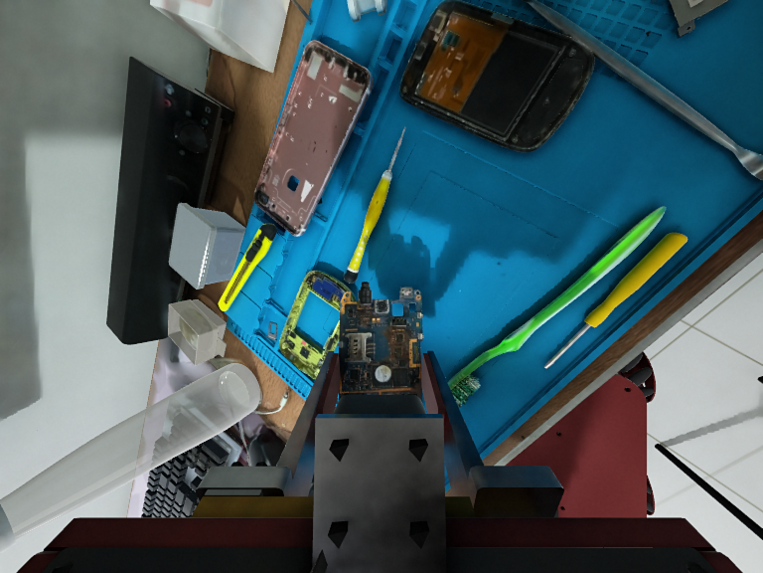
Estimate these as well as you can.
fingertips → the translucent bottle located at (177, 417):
0.222 m
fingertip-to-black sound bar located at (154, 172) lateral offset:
left 0.207 m
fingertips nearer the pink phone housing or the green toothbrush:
the green toothbrush
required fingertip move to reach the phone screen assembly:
right 0.071 m, up 0.159 m, forward 0.058 m
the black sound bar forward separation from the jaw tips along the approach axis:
0.115 m
